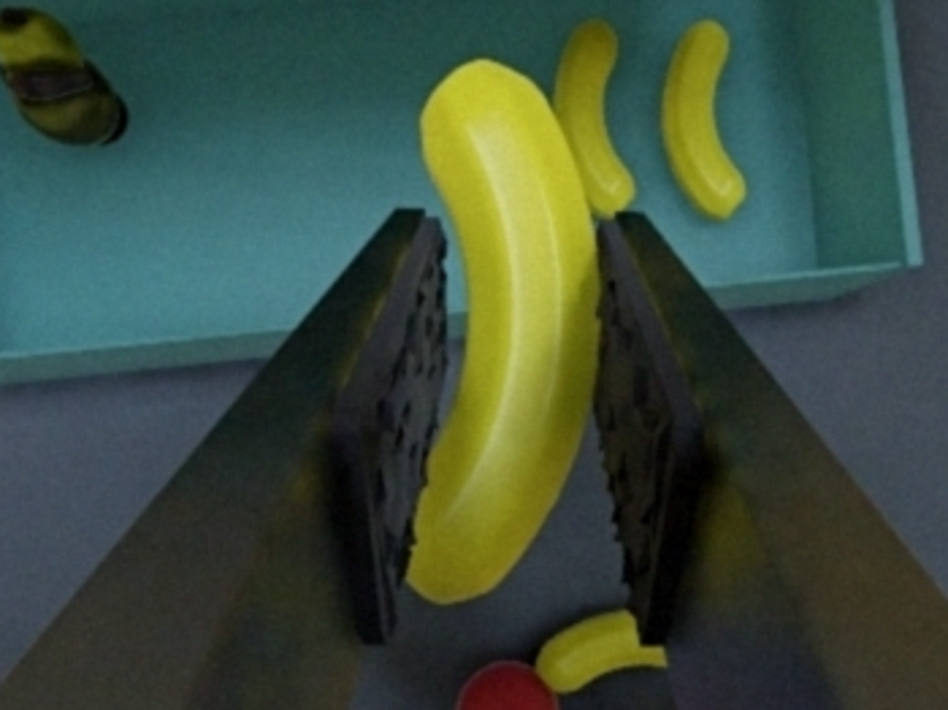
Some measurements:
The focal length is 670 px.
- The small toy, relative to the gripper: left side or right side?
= left
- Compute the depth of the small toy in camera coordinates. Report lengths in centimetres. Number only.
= 20.3
